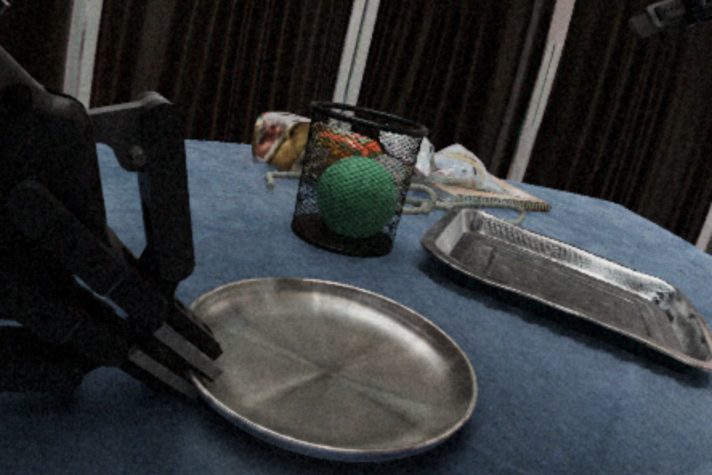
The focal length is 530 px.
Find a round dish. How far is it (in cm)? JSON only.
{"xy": [323, 389], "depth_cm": 23.0}
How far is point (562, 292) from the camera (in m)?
0.402
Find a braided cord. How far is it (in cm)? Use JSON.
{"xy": [446, 206], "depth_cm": 55.0}
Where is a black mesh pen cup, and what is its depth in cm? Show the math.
Pixel: (379, 247)
Edge pixels: (301, 168), (407, 194)
Span in pixels = √((407 - 301)² + (194 - 168)²) = 109 px
Physical span ≈ 8.0 cm
Depth = focal length · physical span / span in pixels = 530 · 8.0 / 109 = 38.9 cm
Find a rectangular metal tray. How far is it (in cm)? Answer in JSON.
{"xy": [645, 300], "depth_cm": 43.6}
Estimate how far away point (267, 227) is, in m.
0.400
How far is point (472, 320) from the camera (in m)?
0.325
